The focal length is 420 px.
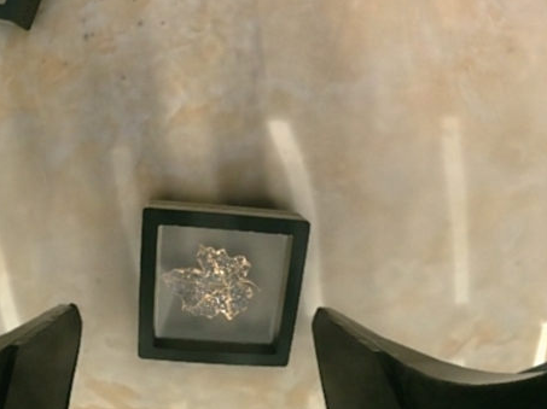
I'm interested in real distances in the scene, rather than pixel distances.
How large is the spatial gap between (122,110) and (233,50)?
56mm

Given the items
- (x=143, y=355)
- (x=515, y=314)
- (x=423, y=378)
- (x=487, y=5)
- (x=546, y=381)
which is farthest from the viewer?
(x=515, y=314)

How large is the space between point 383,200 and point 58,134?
0.514 ft

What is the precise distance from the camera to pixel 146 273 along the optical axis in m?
0.166

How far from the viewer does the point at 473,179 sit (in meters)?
0.209

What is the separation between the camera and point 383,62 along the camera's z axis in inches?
7.52

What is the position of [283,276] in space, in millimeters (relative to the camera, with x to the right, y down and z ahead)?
(5, 32, 185)

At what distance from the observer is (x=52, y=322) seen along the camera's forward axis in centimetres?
10.9

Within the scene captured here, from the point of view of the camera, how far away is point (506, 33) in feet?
0.657

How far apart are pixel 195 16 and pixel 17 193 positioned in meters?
0.116

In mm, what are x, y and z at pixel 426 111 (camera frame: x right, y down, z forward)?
(77, -47, 199)

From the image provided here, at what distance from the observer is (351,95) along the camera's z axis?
191mm

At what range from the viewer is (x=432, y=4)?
7.51 inches

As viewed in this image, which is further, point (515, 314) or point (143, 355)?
point (515, 314)

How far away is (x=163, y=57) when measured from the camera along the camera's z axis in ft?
0.571

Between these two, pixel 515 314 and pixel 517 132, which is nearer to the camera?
pixel 517 132

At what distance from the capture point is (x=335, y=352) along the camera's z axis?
0.416 ft

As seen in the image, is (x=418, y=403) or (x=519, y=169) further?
(x=519, y=169)

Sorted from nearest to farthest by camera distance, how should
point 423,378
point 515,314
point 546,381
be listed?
1. point 546,381
2. point 423,378
3. point 515,314

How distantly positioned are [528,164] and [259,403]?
0.205 metres

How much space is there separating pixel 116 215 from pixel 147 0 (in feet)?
0.329

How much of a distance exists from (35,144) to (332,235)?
14.7 centimetres

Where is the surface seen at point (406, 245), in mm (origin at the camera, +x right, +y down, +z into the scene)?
(69, 20, 208)
